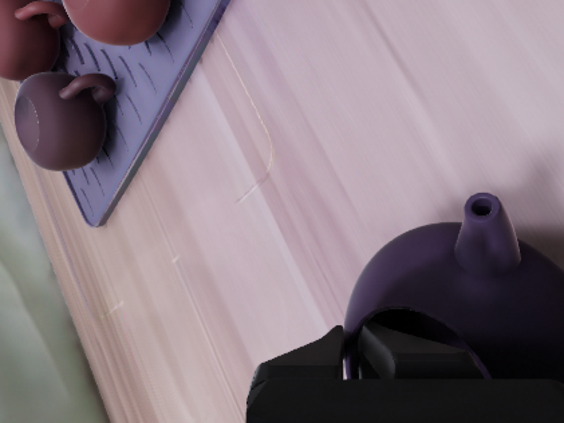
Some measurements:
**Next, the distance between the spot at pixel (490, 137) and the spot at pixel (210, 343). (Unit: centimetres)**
around 26.2 cm

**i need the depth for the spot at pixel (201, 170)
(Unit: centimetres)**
around 33.3 cm

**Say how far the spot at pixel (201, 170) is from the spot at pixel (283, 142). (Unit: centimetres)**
around 8.4 cm

